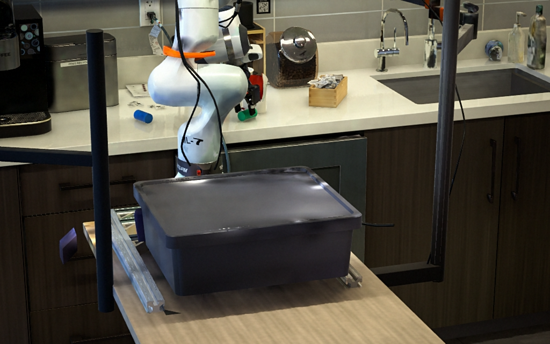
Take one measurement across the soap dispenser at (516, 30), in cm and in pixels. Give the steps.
Real span ≈ 18.5 cm
Edge pixels: (515, 62), (518, 11)
Span in pixels = √((518 - 515)² + (62 - 11)²) = 51 px
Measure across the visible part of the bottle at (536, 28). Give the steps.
Real span ≈ 22.9 cm
Edge pixels: (535, 69), (538, 4)
Span in pixels = √((538 - 535)² + (69 - 4)²) = 65 px
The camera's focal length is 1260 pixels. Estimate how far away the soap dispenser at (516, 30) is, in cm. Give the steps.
Distance from the camera = focal length · real span / span in pixels = 1260 · 18.5 / 51 = 457.1 cm
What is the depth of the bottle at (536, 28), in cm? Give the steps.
Distance from the camera = focal length · real span / span in pixels = 1260 · 22.9 / 65 = 443.9 cm
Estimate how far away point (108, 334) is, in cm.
385.8
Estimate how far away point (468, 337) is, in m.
4.391
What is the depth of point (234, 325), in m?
2.718
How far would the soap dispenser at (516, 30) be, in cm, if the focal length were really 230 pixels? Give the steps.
Distance from the camera = focal length · real span / span in pixels = 230 · 18.5 / 51 = 83.4 cm
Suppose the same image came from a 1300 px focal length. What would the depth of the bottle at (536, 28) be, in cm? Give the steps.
Distance from the camera = focal length · real span / span in pixels = 1300 · 22.9 / 65 = 458.0 cm
